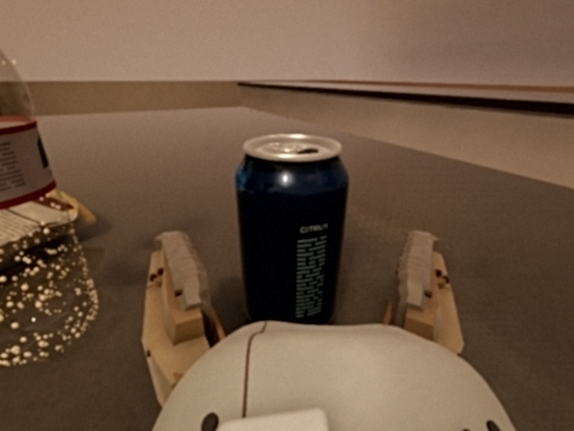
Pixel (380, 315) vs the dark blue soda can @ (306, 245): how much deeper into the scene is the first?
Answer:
around 59 mm
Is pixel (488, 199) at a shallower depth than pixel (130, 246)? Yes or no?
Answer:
no
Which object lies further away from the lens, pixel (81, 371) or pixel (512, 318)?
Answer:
pixel (512, 318)
